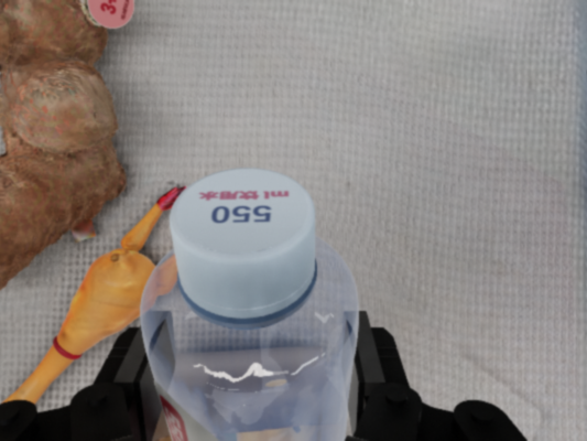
> depth of the orange rubber chicken at pixel <113, 294>
Don't use digits.
fifty-three centimetres
> For this image, determine the depth of the surface at <583, 292>. Don't use digits.
sixty centimetres
> What is the depth value of the surface at <99, 391>? Don't use digits.
thirteen centimetres
> What is the depth value of the surface at <471, 66>? Don't use digits.
sixty-two centimetres
> I need to know if the surface at <49, 314> is closer than 20 centimetres to the camera. True or false?
false
> Please report the distance between the lens and the surface at <105, 50>. Don't use digits.
sixty-two centimetres
